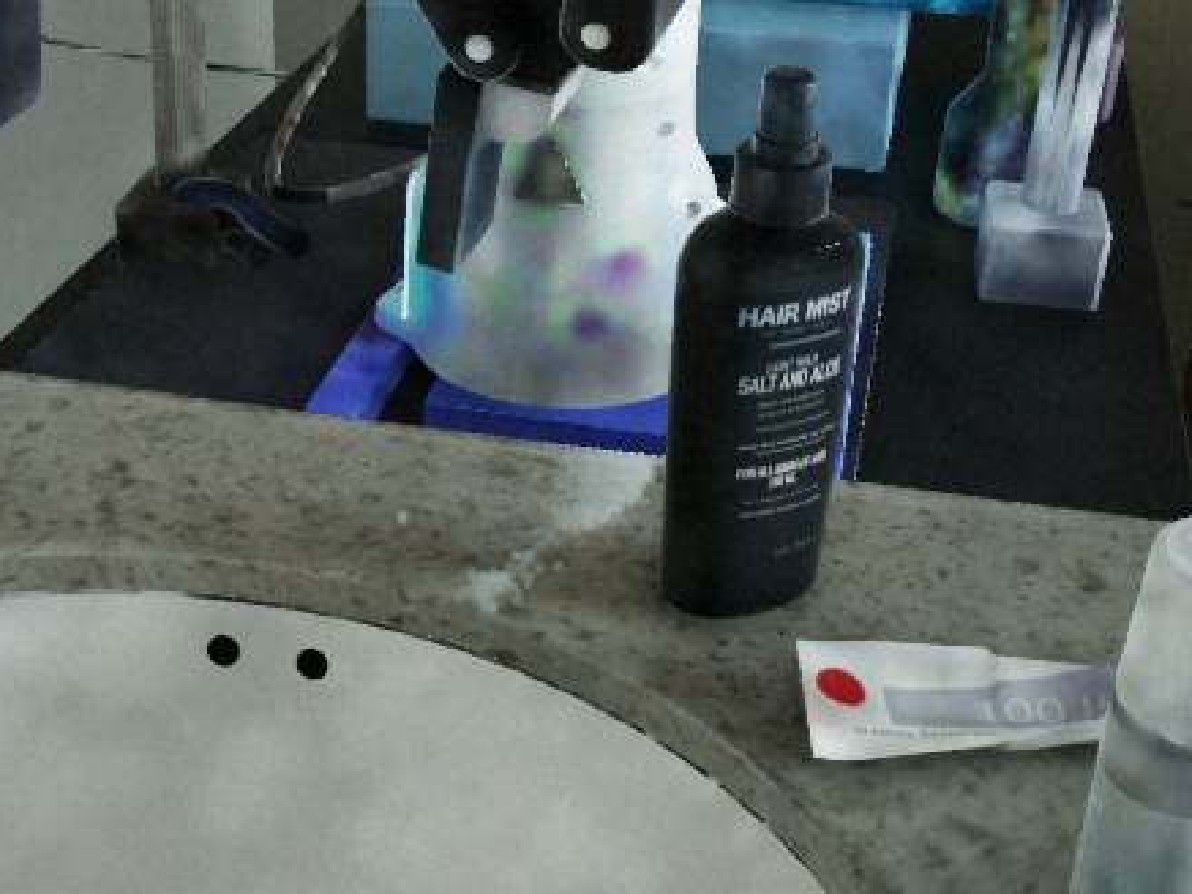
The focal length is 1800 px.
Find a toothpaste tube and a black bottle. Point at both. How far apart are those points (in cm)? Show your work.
Toothpaste tube: at (980, 701), depth ≈ 52.2 cm
Black bottle: at (724, 541), depth ≈ 55.4 cm
Difference in the image plane ≈ 8.1 cm
Depth difference = 55.4 − 52.2 = 3.2 cm
Straight-line distance = √(difference in the image plane² + depth difference²) = √(8.1² + 3.2²) = 8.7 cm
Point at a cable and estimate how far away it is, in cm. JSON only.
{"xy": [399, 173], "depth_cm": 99.4}
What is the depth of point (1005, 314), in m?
1.002
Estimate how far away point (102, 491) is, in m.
0.638
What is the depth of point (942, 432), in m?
0.888
